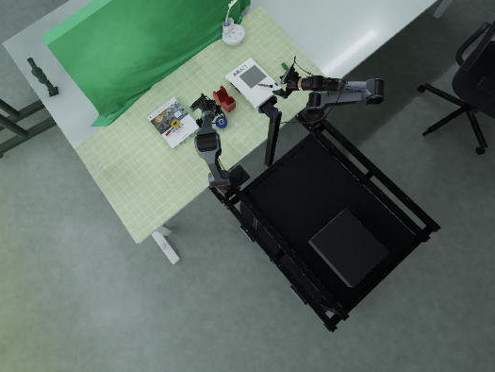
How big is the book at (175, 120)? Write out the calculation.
True size ≈ 18.2 cm
Opposite edges: (160, 133), (186, 111)
Size in pixels = sqrt((186 - 160)^2 + (133 - 111)^2) = 34 px
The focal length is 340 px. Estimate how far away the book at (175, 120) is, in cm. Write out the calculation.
Depth = focal length * true size / size in pixels = 340 * 18.2 / 34 = 182.0 cm
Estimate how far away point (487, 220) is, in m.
2.230
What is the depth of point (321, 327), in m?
2.100
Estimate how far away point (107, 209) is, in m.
2.463
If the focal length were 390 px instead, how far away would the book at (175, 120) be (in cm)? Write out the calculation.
Depth = focal length * true size / size in pixels = 390 * 18.2 / 34 = 208.8 cm
